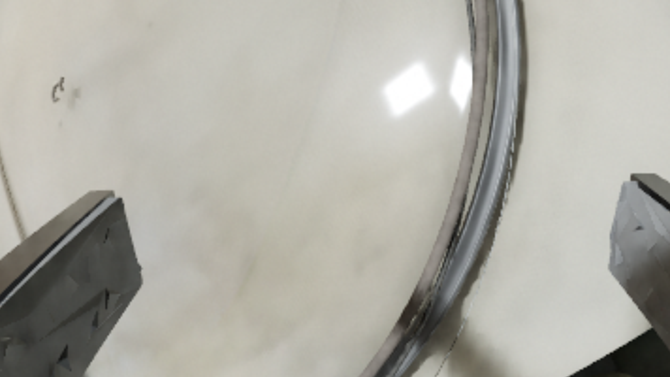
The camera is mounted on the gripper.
Question: How much up or down, in end-effector terms, separates the jaws' aim from the surface at (541,336)? I need it in cm. A rough figure will do. Leave out the unit. Positive means down.
Answer: 7

Question: how far do I still have to push forward to be even with the surface at (574,253)
I need it in cm. A rough figure will do. Leave out the unit.
Answer: 7

Question: In the approach direction, what's the distance between the fingertips and the surface at (541,336)? I need it in cm. A rough figure will do. Leave out the unit.
Answer: 7

Question: How far left or right should I steer the arm to line up with the surface at (574,253)? I need it in cm. A rough figure will do. Leave out the unit. Positive means right.
Answer: 7

